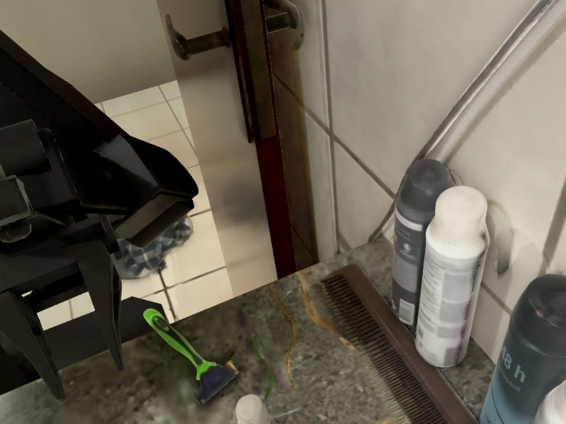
- How far is the brown comb at 354,277 from where the picture was taken in inches?
- Judging by eye, the brown comb at 354,277 is 20.3in from the camera.
- Estimate the distance between the camera and the green razor at 209,383. I need it in inches.
- From where the picture was taken, the green razor at 209,383 is about 17.3in away.
- Of the two, the point at 331,327 and the white spray can at 450,296, which one is farther back?
- Between the point at 331,327 and the white spray can at 450,296, the one lying at greater depth is the point at 331,327.
- How far does the camera sit from the point at 480,377 in inches?
- The z-distance from the camera to the point at 480,377 is 16.9in.
- Camera-wise, the point at 17,245 or the point at 236,81, which is closer?
- Between the point at 17,245 and the point at 236,81, the lens is nearest to the point at 17,245.
- Under 30in from the camera, the point at 58,232?
- yes
- How far is the point at 165,15 from where the picture was taken in inches?
- The distance from the camera to the point at 165,15 is 22.7in.
- Find out if the point at 262,391 is farther than 9in from the camera
- yes
